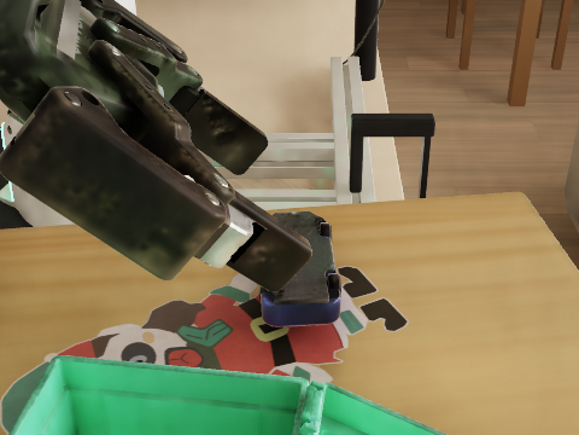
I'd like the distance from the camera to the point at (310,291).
Approx. 12.2 inches
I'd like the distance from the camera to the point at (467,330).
Approx. 12.7 inches
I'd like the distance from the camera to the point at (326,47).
Approx. 46.8 inches
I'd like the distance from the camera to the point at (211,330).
Approx. 12.8 inches
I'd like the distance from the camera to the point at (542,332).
Approx. 12.6 inches
